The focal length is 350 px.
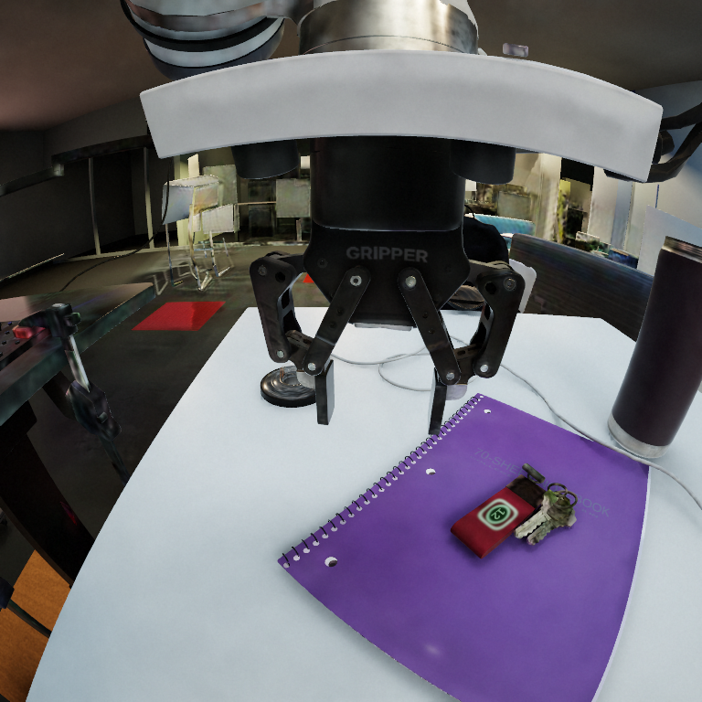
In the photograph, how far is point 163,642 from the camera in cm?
12.9

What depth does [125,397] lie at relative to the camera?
1.55 meters

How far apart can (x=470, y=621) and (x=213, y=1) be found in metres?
0.32

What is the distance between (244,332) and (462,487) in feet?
1.32

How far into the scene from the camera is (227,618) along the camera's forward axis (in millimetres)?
152

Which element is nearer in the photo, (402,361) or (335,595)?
(335,595)

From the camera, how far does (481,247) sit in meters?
0.88

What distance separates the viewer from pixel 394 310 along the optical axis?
17.3cm

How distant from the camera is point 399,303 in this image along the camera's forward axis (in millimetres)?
171

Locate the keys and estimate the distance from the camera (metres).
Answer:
(523, 499), 0.213 metres

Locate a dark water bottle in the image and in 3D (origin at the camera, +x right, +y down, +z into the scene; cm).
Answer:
[673,339], at (28.6, -1.0, 21.5)

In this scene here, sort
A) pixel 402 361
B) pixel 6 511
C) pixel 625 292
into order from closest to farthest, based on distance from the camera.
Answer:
pixel 6 511
pixel 402 361
pixel 625 292

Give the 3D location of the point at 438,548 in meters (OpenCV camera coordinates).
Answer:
(0.055, 0.125, 0.191)

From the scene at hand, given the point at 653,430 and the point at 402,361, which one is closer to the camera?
the point at 653,430

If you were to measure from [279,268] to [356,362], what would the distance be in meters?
0.27

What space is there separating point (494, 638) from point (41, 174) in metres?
0.86

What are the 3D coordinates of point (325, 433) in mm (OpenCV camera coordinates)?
(-23, 76, 315)

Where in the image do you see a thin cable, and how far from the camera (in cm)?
(586,434), 27.4 cm

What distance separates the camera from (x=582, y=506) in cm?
20.8

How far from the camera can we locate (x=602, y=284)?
1.32 meters
